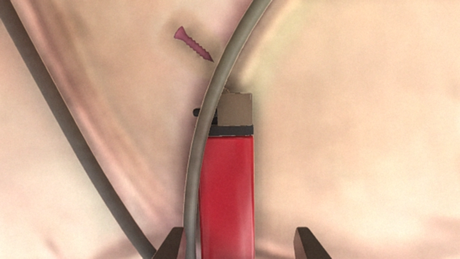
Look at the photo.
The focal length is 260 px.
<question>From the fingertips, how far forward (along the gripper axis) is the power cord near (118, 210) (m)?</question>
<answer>~0.006 m.</answer>
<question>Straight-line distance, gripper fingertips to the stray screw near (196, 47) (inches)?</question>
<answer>~3.0 in.</answer>
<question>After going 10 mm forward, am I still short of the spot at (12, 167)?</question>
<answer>Yes.</answer>
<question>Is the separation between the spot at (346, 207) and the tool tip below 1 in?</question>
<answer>No.</answer>
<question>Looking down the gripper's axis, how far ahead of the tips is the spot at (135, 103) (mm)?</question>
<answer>~40 mm.</answer>
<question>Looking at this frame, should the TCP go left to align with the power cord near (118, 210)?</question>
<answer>Yes.</answer>
